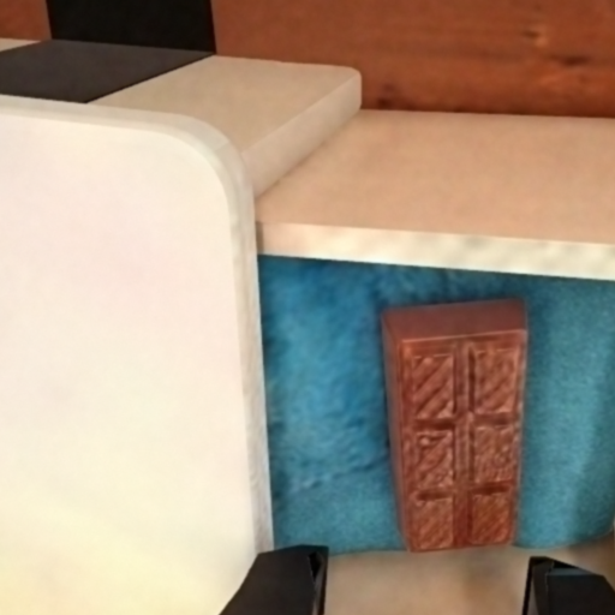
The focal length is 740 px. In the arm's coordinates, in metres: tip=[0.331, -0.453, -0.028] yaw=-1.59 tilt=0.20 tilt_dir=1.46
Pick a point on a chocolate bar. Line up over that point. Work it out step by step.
Chocolate bar: at (448, 501)
Going straight down, the gripper lands at: (450, 462)
Error right in the picture: about 0.000 m
Error up in the picture: about -0.012 m
Picture right, in the arm's axes = (cos(yaw), sin(yaw)) = (cos(-1.59), sin(-1.59)) = (-0.019, -1.000)
Picture up, in the arm's axes = (-sin(yaw), cos(yaw)) = (1.000, -0.019)
Move = error right * picture right + error up * picture up = 0.000 * (-0.019, -1.000) + (-0.012) * (1.000, -0.019) = (-0.012, 0.000) m
Goal = tip + move = (0.331, -0.453) + (-0.012, 0.000) = (0.319, -0.453) m
Distance to move = sqrt((-0.012)^2 + 0.000^2) = 0.012 m
Already lined up (within 0.02 m)? 0.012 < 0.02, so yes
